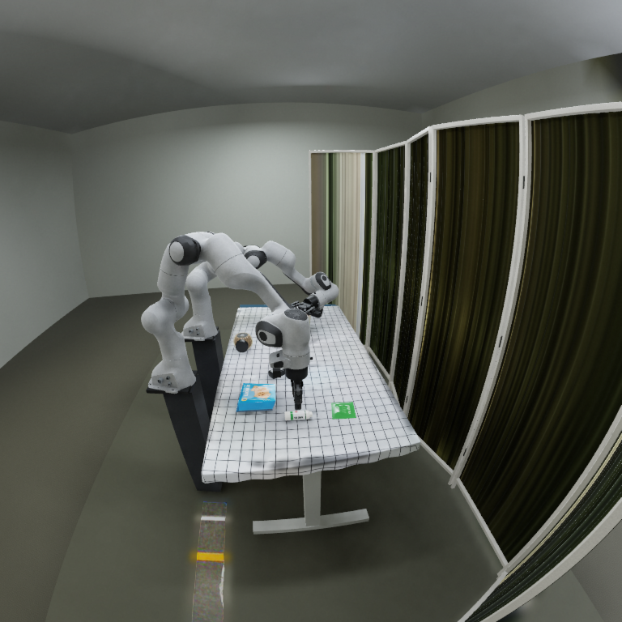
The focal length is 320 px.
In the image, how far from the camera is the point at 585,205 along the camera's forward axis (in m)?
0.668

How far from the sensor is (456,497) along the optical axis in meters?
1.408

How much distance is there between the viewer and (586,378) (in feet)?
2.316

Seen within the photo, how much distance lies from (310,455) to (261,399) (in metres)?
0.307

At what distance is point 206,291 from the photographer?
1.622m

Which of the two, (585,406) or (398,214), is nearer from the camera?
(585,406)

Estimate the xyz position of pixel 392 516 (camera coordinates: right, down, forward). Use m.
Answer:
(0.420, 1.060, 1.354)

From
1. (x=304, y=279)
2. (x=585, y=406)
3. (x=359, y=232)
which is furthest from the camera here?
(x=359, y=232)

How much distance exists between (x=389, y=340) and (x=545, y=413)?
5.164ft

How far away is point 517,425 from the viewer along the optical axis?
103.3cm

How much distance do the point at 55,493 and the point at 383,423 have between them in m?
1.975

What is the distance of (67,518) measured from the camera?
1122 mm

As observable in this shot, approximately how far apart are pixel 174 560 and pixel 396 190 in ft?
8.499

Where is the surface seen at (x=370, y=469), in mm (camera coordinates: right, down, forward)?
(351, 933, 1678)

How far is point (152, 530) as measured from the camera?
120.7 cm

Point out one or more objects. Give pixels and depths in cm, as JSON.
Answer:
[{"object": "blue cookie package", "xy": [260, 400], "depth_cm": 114.0}]

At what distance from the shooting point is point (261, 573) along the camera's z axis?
41.77 inches

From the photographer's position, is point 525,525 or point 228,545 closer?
point 525,525
